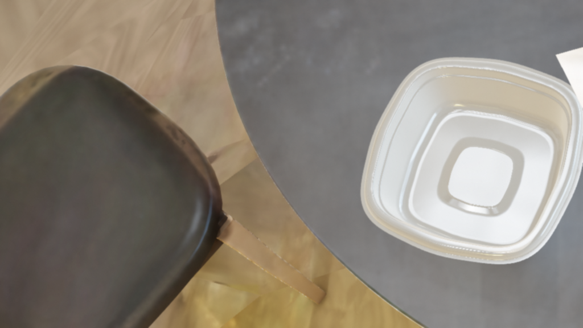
- the clear plastic container near x=450, y=147 depth: 82 cm
- the spot at pixel x=157, y=66 to the clear plastic container near x=450, y=147 dist: 123 cm
- deeper of the spot at pixel x=93, y=142 and the spot at pixel x=577, y=244: The spot at pixel x=93, y=142
- the spot at pixel x=197, y=255 depth value: 122 cm
